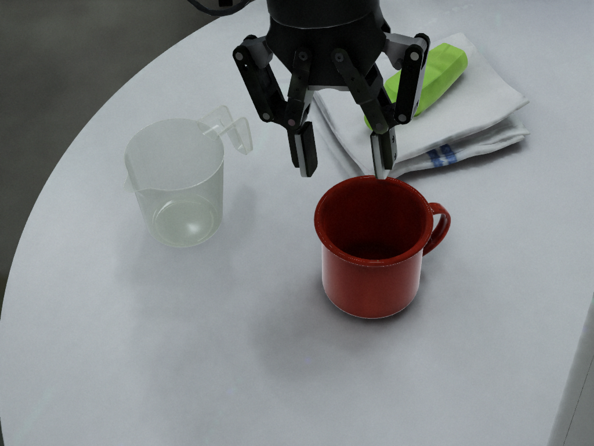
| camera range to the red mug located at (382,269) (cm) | 80.8 |
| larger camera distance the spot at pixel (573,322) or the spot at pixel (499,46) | spot at pixel (499,46) |
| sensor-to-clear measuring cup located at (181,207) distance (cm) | 86.3 |
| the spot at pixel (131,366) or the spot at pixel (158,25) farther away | spot at pixel (158,25) |
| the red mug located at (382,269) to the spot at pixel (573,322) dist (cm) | 16.9 |
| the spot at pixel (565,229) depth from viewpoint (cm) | 92.0 |
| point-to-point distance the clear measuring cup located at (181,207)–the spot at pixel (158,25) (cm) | 150.1 |
